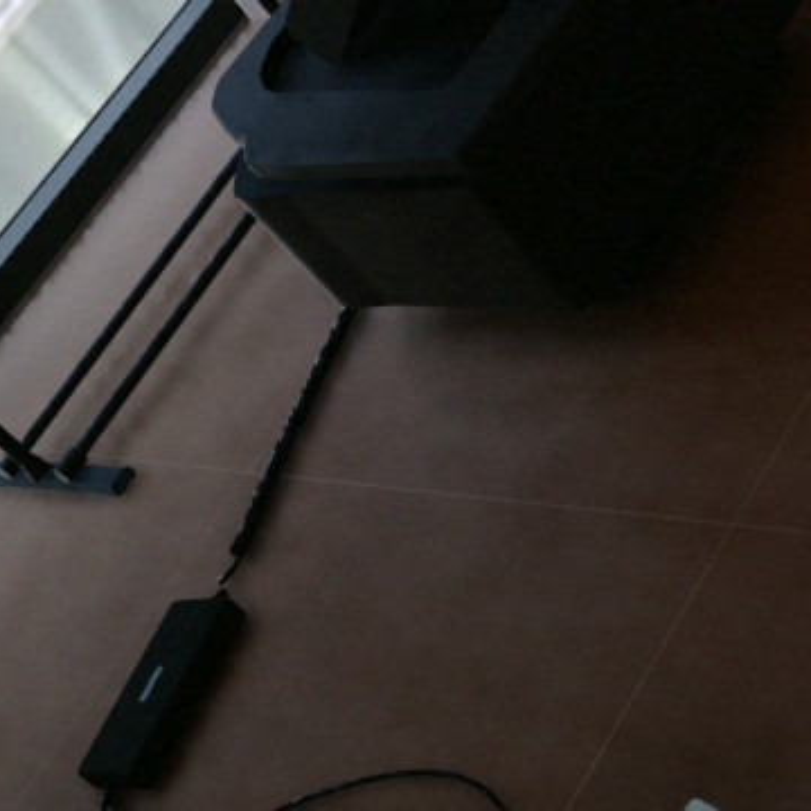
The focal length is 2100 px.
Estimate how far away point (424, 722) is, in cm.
183.1
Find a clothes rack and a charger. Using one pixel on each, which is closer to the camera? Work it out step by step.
Clothes rack: at (16, 476), depth ≈ 267.0 cm
Charger: at (165, 663), depth ≈ 210.5 cm
Depths: 210.5 < 267.0
Answer: charger
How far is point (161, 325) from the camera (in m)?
2.753
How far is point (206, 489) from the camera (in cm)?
237.0
